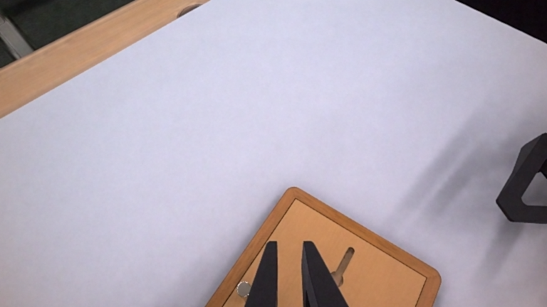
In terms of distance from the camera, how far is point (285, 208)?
23.6cm

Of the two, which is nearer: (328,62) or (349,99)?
(349,99)

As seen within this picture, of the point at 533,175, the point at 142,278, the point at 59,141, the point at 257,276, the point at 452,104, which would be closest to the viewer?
the point at 257,276

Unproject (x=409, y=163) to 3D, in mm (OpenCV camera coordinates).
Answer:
(119, 9, 281)

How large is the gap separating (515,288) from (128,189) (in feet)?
0.999

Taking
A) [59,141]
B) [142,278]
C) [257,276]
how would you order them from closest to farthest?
[257,276] → [142,278] → [59,141]

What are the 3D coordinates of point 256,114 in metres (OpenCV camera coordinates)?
(-0.017, -0.038, 0.307)

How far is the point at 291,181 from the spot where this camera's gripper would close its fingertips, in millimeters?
161

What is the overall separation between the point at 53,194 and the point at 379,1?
0.408 m

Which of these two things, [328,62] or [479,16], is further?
[479,16]

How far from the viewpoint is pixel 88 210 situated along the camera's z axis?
256 millimetres

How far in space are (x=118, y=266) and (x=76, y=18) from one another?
1.666 metres

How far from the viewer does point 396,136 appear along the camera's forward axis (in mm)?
295

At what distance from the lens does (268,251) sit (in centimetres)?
9.9

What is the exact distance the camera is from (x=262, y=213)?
0.840 feet

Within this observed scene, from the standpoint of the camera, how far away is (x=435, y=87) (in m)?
0.326

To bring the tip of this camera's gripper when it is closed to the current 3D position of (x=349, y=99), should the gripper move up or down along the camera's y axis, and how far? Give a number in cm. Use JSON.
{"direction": "up", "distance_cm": 8.8}

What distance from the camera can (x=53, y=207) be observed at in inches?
10.13

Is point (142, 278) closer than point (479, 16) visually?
Yes

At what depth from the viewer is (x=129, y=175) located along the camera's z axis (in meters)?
0.272

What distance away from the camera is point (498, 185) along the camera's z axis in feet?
0.888

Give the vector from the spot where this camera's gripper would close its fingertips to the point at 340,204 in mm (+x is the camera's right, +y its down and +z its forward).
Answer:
(49, 7, 150)

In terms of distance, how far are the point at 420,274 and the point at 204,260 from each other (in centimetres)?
15.1

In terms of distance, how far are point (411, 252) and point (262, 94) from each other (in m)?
0.194

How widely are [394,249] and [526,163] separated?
0.101 m

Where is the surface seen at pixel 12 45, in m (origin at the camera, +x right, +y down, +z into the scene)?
(-1.053, -0.435, 1.286)

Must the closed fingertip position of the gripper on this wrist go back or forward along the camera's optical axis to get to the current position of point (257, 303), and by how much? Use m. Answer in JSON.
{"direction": "back", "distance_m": 0.033}
